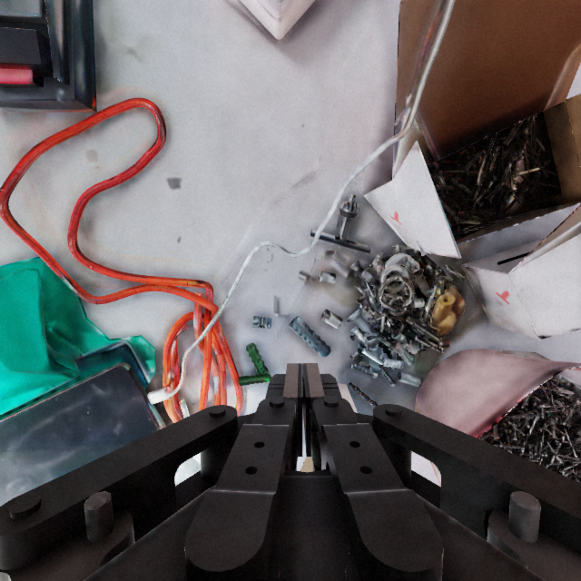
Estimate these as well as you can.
camera-to-ribbed wall plug located at [294, 325] distance (centimetres) ... 28
farther object (the orange coiled cable located at [83, 125] | pixel [34, 530]) ... orange coiled cable located at [83, 125]
pixel [446, 444] depth from viewpoint (centimetres) ... 9
